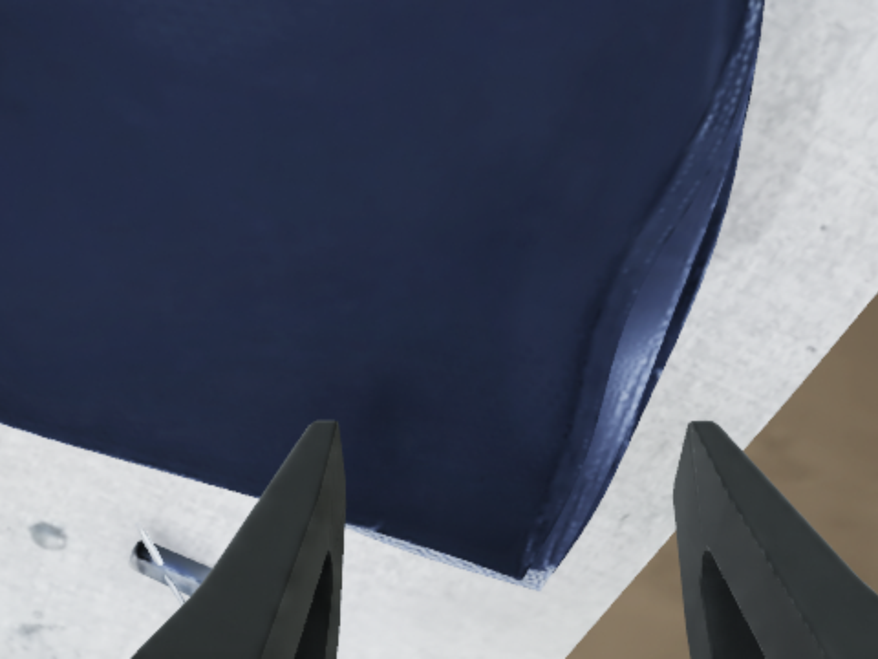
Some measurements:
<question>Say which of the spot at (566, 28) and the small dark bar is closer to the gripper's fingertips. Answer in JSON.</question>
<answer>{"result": "spot at (566, 28)"}</answer>
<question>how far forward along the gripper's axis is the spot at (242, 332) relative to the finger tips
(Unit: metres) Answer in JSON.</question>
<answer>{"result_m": 0.026}</answer>
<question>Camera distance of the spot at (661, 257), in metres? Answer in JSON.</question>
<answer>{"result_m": 0.135}</answer>
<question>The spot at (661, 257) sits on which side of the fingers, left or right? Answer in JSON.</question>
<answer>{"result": "right"}</answer>
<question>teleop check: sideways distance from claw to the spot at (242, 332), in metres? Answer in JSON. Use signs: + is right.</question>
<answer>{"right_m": -0.038}</answer>
